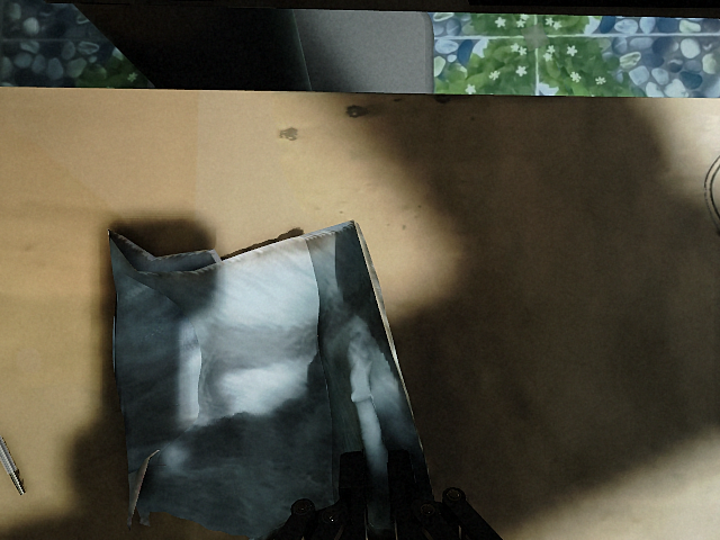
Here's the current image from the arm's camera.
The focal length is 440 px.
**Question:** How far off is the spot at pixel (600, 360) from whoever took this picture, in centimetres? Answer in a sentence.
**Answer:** The spot at pixel (600, 360) appears at a camera distance of 25.7 centimetres.

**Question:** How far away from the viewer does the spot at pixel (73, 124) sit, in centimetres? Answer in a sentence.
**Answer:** Seen from the camera, the spot at pixel (73, 124) lies at a depth of 26.3 centimetres.

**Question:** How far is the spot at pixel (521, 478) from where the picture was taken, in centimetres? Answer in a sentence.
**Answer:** The spot at pixel (521, 478) has a depth from the camera of 25.4 centimetres.

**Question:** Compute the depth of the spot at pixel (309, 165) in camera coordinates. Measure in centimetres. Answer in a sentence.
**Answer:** The spot at pixel (309, 165) has a depth from the camera of 26.2 centimetres.

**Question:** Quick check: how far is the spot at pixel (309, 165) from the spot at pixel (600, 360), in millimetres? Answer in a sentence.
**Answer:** The segment joining the spot at pixel (309, 165) and the spot at pixel (600, 360) has a length of 206 millimetres.

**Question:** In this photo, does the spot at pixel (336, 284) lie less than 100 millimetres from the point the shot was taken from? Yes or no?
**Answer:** No.

